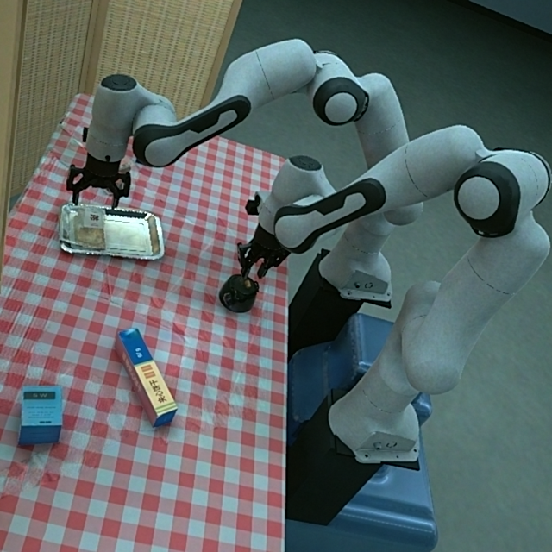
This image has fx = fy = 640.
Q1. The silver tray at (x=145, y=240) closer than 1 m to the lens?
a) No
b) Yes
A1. a) No

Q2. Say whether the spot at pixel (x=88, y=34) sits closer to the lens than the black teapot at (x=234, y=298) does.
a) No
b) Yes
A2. a) No

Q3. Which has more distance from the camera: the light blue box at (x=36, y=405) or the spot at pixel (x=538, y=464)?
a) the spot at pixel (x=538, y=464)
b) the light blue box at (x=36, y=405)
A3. a) the spot at pixel (x=538, y=464)

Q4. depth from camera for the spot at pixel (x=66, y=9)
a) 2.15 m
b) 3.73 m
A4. a) 2.15 m

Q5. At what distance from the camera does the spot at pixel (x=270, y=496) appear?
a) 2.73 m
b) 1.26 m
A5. b) 1.26 m

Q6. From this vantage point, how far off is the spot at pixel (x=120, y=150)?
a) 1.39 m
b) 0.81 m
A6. a) 1.39 m

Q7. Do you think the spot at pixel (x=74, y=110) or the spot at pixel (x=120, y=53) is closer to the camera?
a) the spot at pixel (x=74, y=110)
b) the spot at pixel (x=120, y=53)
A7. a) the spot at pixel (x=74, y=110)

